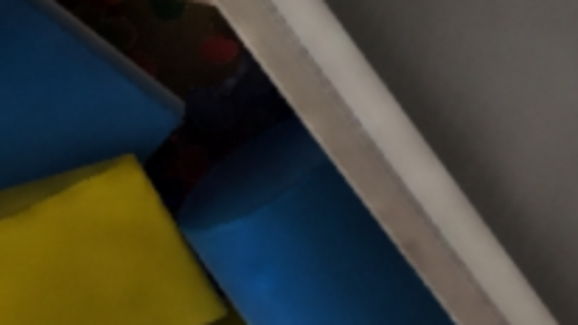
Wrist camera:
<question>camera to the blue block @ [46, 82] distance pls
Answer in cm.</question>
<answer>About 14.4 cm from the camera.</answer>
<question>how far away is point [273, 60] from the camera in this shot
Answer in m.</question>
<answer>That's 0.105 m.</answer>
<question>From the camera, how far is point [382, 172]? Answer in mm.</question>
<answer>Depth: 110 mm.</answer>
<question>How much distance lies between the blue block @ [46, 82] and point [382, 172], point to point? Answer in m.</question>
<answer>Straight line: 0.056 m.</answer>
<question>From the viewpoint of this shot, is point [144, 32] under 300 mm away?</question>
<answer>yes</answer>
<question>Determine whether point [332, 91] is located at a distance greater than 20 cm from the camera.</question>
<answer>no</answer>
